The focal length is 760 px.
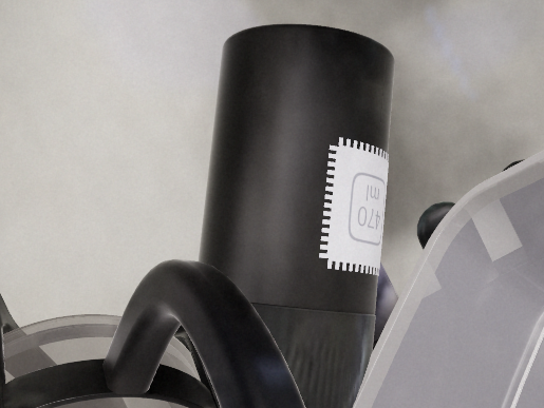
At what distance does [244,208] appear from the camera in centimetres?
29.1

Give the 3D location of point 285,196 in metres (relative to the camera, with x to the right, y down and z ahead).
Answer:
(0.005, -0.003, 0.287)

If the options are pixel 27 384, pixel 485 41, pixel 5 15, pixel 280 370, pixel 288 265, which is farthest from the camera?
pixel 485 41

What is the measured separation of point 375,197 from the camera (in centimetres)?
30.3

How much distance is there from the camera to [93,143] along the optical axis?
395 millimetres

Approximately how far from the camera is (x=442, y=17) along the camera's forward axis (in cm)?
39.8

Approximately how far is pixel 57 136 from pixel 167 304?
23.3cm

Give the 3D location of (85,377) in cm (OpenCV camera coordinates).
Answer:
(-5.3, 4.9, 21.6)

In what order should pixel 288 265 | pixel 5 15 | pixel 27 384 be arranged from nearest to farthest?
pixel 27 384 < pixel 288 265 < pixel 5 15

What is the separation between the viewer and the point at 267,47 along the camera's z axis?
0.297m

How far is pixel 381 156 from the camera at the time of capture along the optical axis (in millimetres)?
308

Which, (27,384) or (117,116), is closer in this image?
(27,384)

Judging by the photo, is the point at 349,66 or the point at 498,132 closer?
the point at 349,66

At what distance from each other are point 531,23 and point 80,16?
0.771ft

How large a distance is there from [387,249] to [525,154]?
3.59 inches

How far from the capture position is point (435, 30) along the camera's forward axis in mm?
399

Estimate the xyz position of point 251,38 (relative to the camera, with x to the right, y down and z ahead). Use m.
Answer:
(-0.008, -0.066, 0.302)

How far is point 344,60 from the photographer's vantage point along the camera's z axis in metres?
0.295

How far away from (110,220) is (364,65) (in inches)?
6.79

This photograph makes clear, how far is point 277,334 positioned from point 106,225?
0.157 metres

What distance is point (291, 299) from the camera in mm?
282

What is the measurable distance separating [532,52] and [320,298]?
8.16 inches
